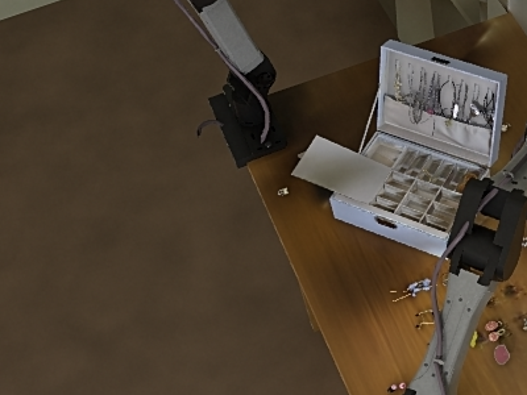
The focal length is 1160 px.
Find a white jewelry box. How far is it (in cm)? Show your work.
Pixel: (373, 181)
Edges: (370, 230), (436, 54)
Span in pixels = √((436 - 370)² + (230 - 54)²) = 188 px
Physical span ≈ 32.6 cm
Depth = focal length × physical span / span in pixels = 1160 × 32.6 / 188 = 201.1 cm
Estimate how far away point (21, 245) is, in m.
3.006
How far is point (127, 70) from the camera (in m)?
3.397
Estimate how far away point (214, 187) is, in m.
3.083
